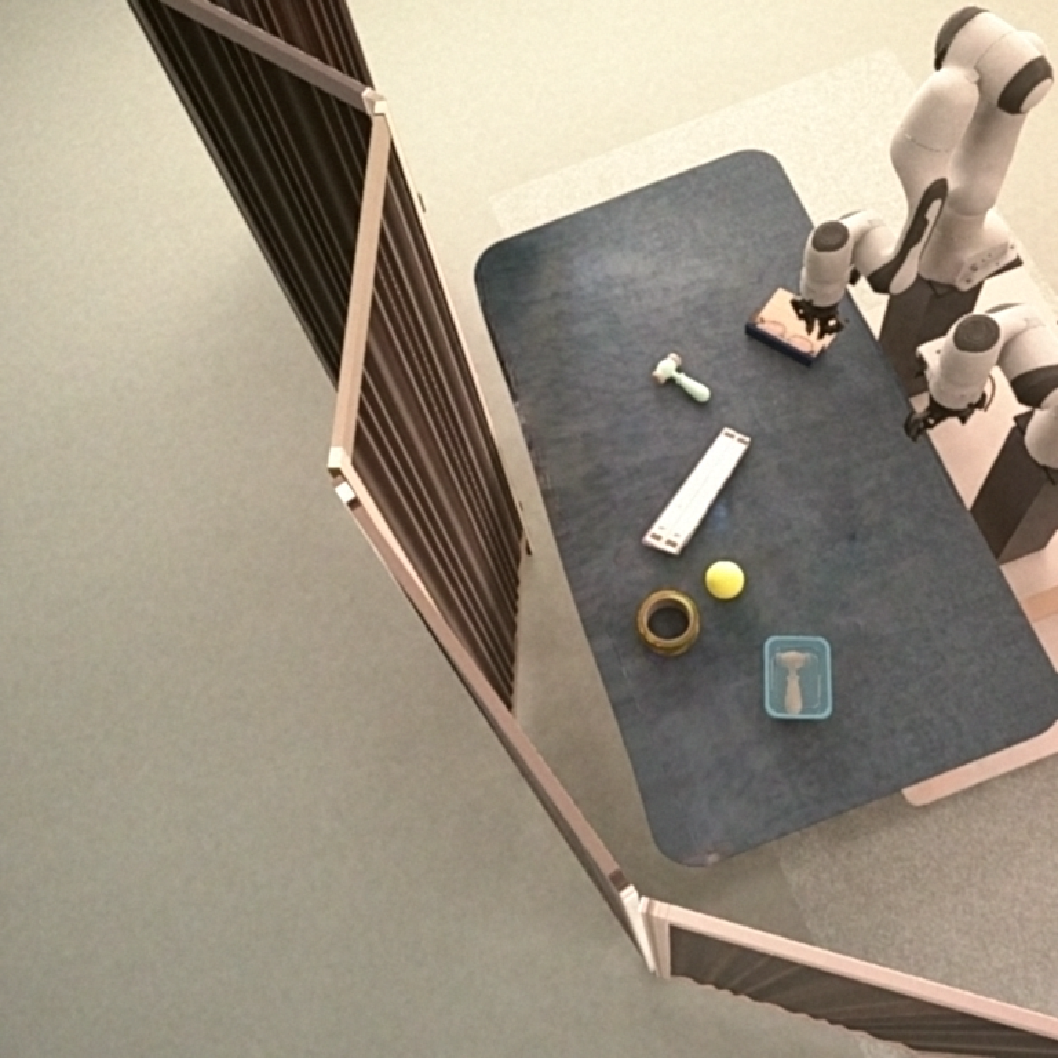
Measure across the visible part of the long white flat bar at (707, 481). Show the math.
Actual size ≈ 31.4 cm
Opposite edges: (658, 549), (742, 435)
Size in pixels = √((742 − 658)² + (549 − 435)²) = 142 px
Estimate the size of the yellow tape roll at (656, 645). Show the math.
Actual size ≈ 12.8 cm
Opposite edges: (668, 591), (668, 655)
Size in pixels = 655 − 591 = 64 px
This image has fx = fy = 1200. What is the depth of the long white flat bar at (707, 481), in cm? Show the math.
Depth = focal length × actual size ÷ size in pixels = 1200 × 31.4 ÷ 142 = 265.4 cm
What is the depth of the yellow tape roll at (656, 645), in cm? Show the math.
Depth = focal length × actual size ÷ size in pixels = 1200 × 12.8 ÷ 64 = 240.0 cm
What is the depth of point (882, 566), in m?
2.424
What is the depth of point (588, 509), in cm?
255.8
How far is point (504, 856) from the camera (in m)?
3.042
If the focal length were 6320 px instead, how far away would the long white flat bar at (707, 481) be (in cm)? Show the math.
Depth = focal length × actual size ÷ size in pixels = 6320 × 31.4 ÷ 142 = 1397.5 cm
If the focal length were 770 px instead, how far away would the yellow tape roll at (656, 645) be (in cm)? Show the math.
Depth = focal length × actual size ÷ size in pixels = 770 × 12.8 ÷ 64 = 154.0 cm
